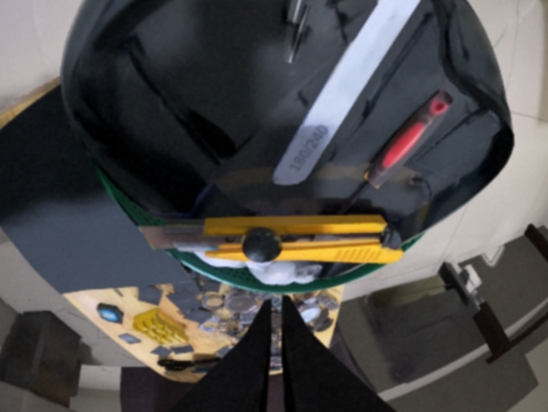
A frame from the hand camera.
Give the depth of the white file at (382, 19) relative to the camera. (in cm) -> 9.5cm
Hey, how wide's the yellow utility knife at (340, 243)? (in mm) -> 29mm
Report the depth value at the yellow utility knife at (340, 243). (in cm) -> 17.6cm
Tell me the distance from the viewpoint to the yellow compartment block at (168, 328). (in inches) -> 12.4in
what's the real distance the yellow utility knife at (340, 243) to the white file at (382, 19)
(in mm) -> 145mm
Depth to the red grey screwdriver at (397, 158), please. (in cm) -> 15.1cm
